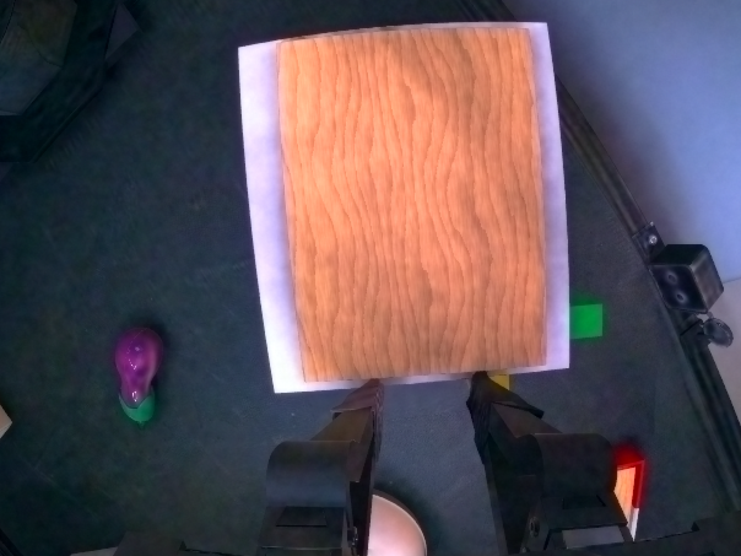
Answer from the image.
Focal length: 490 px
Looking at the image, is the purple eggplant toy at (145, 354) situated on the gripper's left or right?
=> I'd say left.
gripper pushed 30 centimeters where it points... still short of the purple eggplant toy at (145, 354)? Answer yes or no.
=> no
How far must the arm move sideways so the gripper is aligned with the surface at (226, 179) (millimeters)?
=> 136 millimeters to the left.
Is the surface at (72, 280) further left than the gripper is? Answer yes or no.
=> yes
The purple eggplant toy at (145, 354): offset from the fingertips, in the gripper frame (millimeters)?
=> Move the gripper 198 millimeters to the left, 51 millimeters down and 132 millimeters forward.
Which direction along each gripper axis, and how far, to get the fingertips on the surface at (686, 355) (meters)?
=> Using the gripper's own axes, the move from the fingertips to the surface at (686, 355) is 0.232 meters to the right, 0.069 meters down and 0.163 meters forward.
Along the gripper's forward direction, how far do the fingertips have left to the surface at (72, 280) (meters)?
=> Around 0.169 meters forward.
